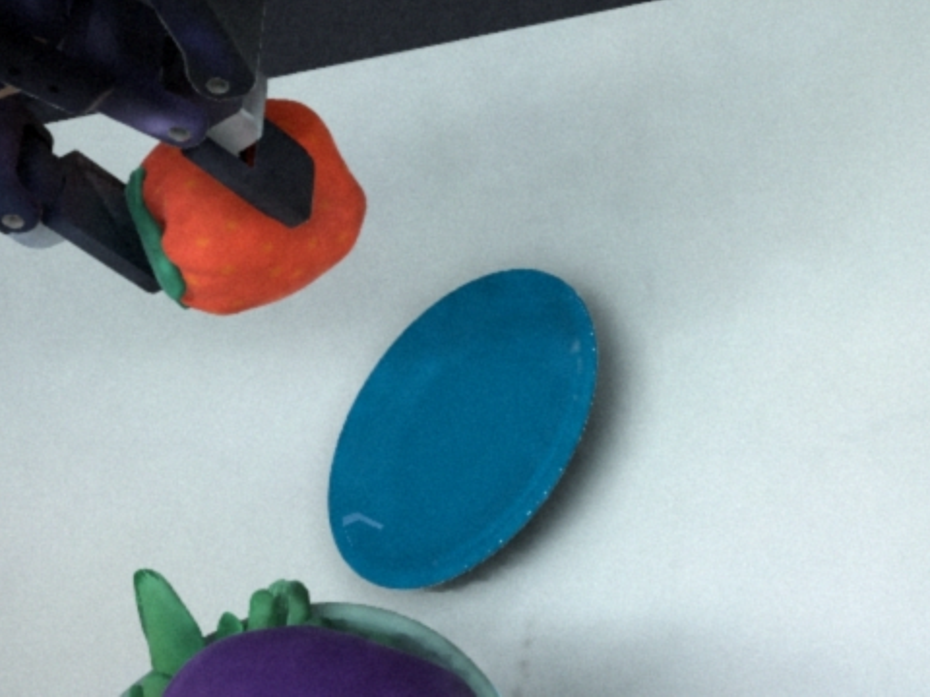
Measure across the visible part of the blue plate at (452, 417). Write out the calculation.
True size: about 9.8 cm
Edge pixels: (363, 578), (561, 281)
Size in pixels = sqrt((561 - 363)^2 + (578 - 281)^2) = 357 px
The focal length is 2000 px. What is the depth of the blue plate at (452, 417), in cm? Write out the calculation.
Depth = focal length * true size / size in pixels = 2000 * 9.8 / 357 = 54.9 cm
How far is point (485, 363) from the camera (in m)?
0.57
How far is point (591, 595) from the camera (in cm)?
51.3
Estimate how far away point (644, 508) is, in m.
0.52
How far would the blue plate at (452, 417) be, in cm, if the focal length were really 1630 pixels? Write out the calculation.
Depth = focal length * true size / size in pixels = 1630 * 9.8 / 357 = 44.7 cm
